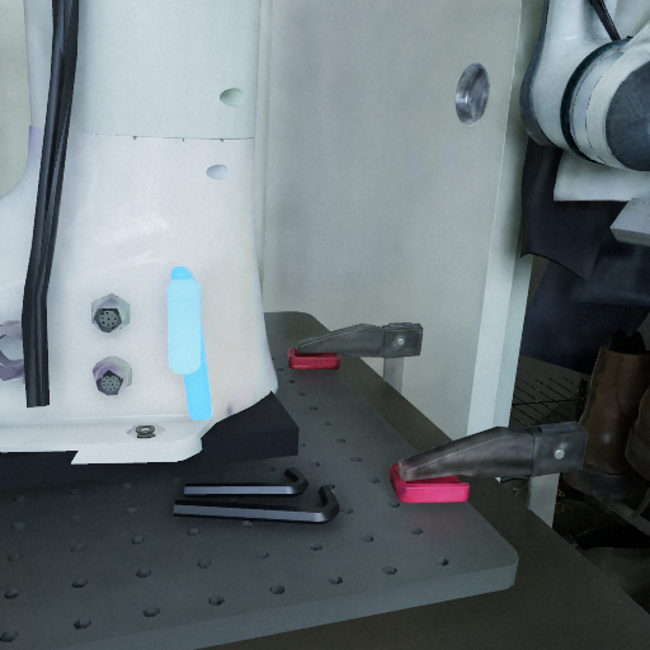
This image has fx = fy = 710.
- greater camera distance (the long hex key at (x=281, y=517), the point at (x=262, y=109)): The point at (x=262, y=109).
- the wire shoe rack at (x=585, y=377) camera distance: 1249mm.
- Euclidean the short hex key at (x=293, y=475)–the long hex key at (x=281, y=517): 38mm.
